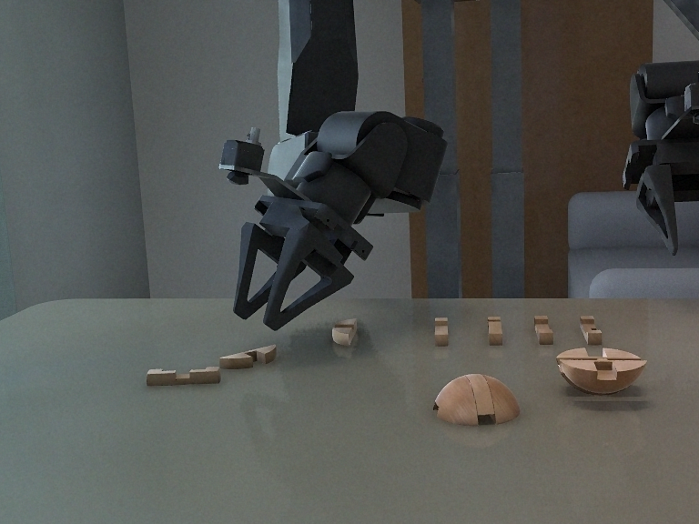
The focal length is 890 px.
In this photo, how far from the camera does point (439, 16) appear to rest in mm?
1240

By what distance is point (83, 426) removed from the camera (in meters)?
0.614

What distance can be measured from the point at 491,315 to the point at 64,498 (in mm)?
477

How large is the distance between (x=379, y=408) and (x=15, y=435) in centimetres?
25.3

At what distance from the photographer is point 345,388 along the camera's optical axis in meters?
0.669

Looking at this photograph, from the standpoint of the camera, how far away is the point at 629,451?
0.537 metres

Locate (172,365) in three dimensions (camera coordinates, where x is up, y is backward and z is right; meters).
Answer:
(-0.088, -0.747, -0.150)

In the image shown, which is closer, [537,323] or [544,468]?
[544,468]

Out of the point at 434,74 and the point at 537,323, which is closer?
the point at 537,323

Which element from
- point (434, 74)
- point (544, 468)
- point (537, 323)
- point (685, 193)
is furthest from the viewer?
point (434, 74)

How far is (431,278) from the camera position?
131.2cm

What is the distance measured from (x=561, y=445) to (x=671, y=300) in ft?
1.288

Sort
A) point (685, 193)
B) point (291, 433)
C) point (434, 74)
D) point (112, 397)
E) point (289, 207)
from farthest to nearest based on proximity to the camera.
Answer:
1. point (434, 74)
2. point (685, 193)
3. point (289, 207)
4. point (112, 397)
5. point (291, 433)

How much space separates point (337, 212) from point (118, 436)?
0.846ft

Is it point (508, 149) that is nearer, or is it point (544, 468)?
point (544, 468)

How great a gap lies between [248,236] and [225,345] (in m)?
0.110

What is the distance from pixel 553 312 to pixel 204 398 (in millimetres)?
370

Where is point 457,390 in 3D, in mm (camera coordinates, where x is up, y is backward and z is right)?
(-86, -599, 72)

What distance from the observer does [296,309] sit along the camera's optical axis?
72.0 cm

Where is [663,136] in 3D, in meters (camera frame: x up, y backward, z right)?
(0.115, -0.831, 0.289)

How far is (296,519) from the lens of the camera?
46.7 cm

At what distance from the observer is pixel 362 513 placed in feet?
1.547

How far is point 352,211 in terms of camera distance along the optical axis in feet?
2.449
